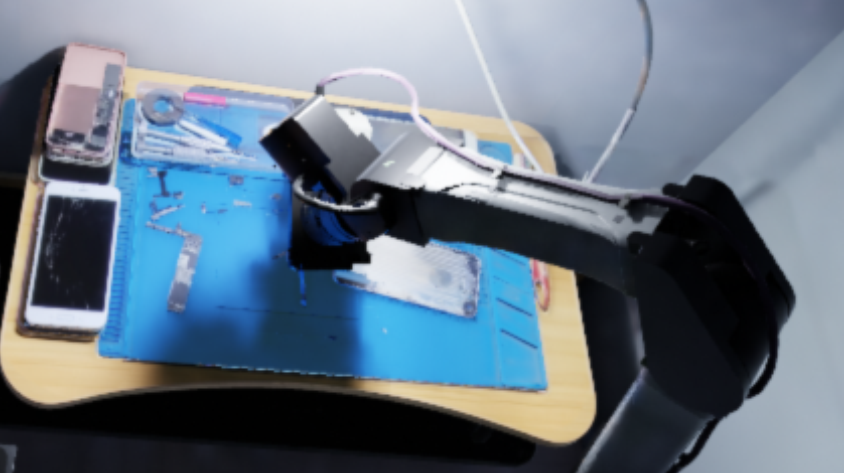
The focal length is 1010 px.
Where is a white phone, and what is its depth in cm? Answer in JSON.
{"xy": [63, 242], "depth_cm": 99.0}
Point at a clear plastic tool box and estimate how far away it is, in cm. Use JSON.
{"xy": [236, 119], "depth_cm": 111.8}
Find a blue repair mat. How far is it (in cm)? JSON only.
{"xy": [242, 310], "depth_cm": 100.7}
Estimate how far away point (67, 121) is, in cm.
105.6
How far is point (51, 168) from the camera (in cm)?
103.9
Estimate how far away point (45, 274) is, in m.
0.968
